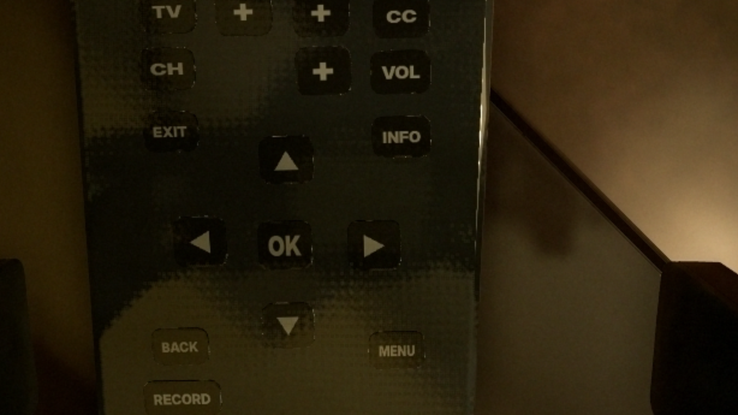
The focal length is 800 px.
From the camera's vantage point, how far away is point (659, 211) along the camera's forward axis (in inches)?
5.47

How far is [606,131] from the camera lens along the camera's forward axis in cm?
13.6

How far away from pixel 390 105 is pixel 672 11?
0.058 metres

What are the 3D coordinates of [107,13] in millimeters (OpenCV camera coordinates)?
(-35, -26, 106)

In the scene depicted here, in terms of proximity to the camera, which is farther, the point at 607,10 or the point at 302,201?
the point at 607,10

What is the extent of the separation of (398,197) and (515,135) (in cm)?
3.4

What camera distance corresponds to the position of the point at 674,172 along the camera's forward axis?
13.8 cm

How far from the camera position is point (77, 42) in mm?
107

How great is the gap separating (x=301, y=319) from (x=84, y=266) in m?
0.049

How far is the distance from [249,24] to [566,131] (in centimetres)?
5.9

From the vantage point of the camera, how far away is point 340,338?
0.380 feet

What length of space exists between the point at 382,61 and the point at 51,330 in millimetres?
81

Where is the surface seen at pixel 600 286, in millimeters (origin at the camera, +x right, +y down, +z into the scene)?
(41, 14, 141)

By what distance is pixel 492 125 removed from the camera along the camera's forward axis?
13.5 cm

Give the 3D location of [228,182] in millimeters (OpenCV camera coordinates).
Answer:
(-19, -3, 111)

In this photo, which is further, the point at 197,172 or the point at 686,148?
the point at 686,148

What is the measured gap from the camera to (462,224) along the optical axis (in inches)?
4.40

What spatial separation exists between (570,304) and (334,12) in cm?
6.9

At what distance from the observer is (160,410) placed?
11.8 cm

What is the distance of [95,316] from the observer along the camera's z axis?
115 mm

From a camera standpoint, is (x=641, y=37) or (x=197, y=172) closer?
(x=197, y=172)
